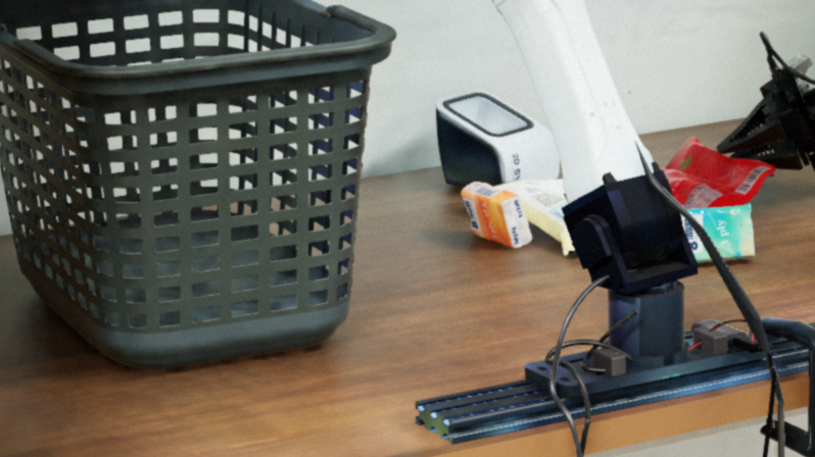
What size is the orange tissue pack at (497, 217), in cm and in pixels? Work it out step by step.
Physical size ~ 6.6 cm
Opposite edges: (487, 183), (505, 245)
Size in pixels = sqrt((505 - 487)**2 + (245 - 183)**2) = 65 px
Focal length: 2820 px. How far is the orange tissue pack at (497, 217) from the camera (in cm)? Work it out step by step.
Depth = focal length * physical size / size in pixels = 2820 * 6.6 / 65 = 286.3 cm
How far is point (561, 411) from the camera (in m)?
2.253
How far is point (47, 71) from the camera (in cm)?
230.4
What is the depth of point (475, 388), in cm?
233.8
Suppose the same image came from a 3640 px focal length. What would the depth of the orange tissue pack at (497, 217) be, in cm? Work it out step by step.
Depth = focal length * physical size / size in pixels = 3640 * 6.6 / 65 = 369.6 cm
